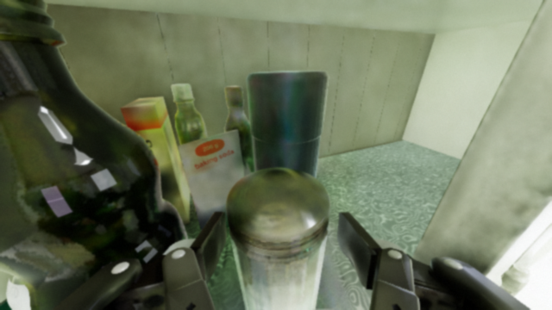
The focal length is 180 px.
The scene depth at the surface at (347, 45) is 36 centimetres.
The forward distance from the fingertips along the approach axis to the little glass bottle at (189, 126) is 13 centimetres.
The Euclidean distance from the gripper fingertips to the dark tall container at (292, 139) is 8 centimetres.
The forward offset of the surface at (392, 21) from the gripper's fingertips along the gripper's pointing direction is 23 centimetres.
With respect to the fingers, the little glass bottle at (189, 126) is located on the left.
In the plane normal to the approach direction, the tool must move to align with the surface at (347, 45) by 14 centimetres to the right and 23 centimetres up.
